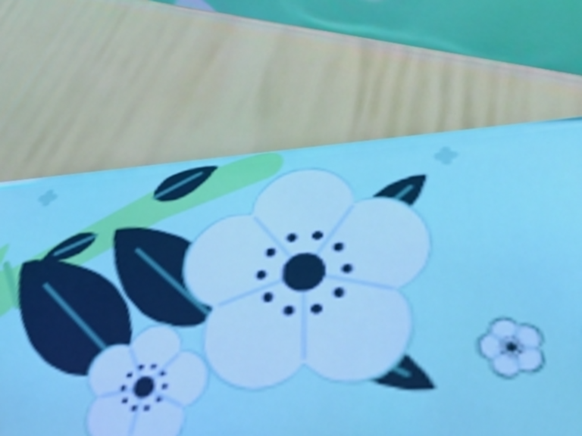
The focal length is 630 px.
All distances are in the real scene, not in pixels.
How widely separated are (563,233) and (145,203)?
3.13 inches

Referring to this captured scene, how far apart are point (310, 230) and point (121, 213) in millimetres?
40

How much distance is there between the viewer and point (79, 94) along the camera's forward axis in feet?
0.706

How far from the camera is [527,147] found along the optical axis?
4.60 inches

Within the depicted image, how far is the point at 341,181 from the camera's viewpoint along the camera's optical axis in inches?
4.79

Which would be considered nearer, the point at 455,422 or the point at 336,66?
the point at 455,422

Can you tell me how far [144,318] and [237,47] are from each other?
0.131 meters

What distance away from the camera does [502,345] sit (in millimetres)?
97

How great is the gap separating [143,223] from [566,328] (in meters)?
0.079

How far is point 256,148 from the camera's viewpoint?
19.7 centimetres

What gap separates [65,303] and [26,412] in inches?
0.82

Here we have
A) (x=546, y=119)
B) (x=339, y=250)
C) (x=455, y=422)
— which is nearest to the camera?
(x=455, y=422)

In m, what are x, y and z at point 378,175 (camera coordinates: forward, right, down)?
(0.121, 0.017, -0.008)

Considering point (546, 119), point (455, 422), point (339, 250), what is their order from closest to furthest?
point (455, 422) < point (339, 250) < point (546, 119)

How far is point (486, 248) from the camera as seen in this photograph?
0.107 metres

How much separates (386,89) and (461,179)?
0.308 ft

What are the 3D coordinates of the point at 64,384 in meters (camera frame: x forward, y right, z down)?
(0.110, -0.040, 0.029)

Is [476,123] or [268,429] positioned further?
[476,123]

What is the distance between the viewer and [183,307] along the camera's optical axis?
0.372 feet

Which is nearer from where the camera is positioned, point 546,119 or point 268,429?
point 268,429

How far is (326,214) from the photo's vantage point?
11.8 centimetres

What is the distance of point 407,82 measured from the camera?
0.670 feet

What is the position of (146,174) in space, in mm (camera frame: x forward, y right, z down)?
(134, -31, -9)
